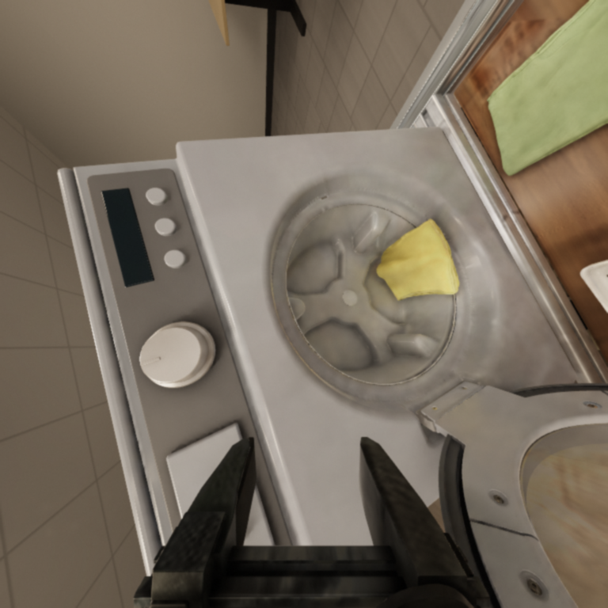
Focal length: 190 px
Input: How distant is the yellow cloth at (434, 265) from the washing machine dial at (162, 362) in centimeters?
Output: 31.7 centimeters
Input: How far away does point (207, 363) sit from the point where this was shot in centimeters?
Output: 14.7 centimeters
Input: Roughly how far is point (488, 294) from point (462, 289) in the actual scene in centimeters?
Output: 2.6 centimeters
